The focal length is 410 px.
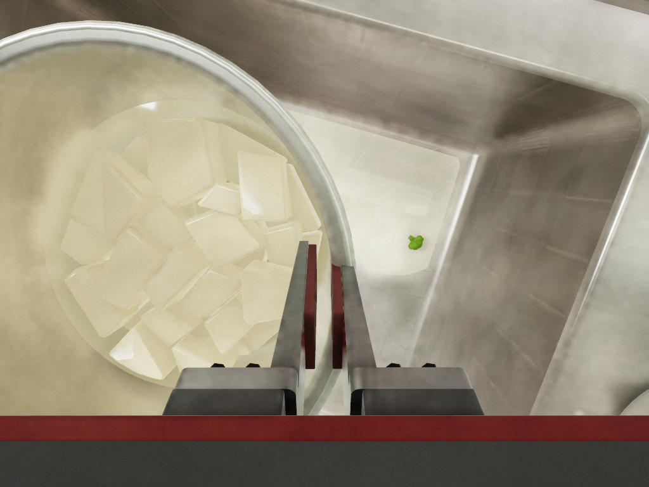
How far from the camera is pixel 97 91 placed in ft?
0.580

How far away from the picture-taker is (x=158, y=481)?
0.066 m

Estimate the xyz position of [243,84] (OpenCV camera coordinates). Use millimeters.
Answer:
(-26, -52, 134)

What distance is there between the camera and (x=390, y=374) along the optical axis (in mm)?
89

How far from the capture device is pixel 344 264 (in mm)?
141

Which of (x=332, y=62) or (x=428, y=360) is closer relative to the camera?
(x=332, y=62)

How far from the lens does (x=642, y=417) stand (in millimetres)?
77

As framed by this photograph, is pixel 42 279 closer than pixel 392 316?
Yes

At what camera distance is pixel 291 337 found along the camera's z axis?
10.9cm

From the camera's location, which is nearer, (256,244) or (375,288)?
(256,244)

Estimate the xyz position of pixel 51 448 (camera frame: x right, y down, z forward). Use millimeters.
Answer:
(-47, 35, 71)

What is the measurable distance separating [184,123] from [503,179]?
0.432 meters

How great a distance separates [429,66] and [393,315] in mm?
429

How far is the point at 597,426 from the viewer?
0.246ft

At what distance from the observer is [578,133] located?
366 millimetres

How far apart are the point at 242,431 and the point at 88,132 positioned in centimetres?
19.1

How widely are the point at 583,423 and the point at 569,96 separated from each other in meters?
0.309

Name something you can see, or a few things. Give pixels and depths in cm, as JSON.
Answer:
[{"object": "pale yellow cube", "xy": [123, 267], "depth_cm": 21.0}]
